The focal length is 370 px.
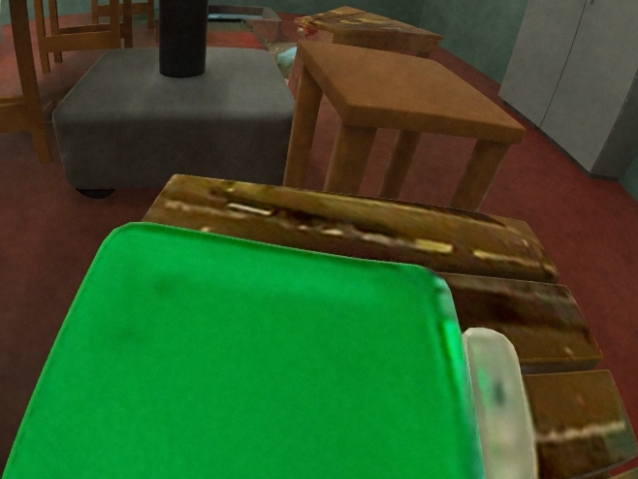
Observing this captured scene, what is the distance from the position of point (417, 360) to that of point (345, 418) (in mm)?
35

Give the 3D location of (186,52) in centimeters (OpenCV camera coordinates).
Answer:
(-32.3, -47.0, 80.0)

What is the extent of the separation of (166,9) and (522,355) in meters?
0.95

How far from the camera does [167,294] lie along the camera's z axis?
119mm

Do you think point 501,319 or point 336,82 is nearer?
point 501,319

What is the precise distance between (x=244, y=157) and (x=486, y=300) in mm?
710

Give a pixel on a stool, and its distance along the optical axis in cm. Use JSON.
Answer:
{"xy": [365, 78], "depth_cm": 51.5}

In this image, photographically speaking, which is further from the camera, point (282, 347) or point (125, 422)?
point (282, 347)

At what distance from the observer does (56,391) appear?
84 millimetres

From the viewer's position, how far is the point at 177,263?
129mm

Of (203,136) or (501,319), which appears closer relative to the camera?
(501,319)

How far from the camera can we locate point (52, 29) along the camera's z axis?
1388mm

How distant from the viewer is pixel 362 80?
1.644 ft

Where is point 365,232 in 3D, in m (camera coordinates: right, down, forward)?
(0.028, -0.004, 0.220)

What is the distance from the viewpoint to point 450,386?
119mm

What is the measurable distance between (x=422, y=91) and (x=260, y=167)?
0.44 metres

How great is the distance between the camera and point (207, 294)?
4.84 inches

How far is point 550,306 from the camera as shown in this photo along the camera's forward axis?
0.20 m
